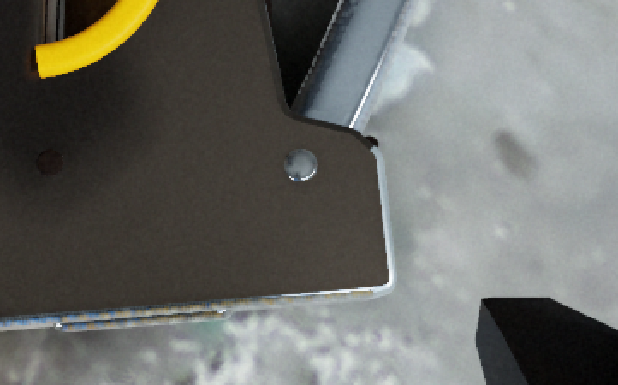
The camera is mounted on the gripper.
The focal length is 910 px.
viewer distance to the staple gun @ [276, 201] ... 16.1 cm
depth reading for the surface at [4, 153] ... 15.8 cm
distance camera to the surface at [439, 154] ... 18.8 cm
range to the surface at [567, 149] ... 19.0 cm
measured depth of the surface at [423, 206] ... 18.6 cm
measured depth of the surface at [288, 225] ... 16.0 cm
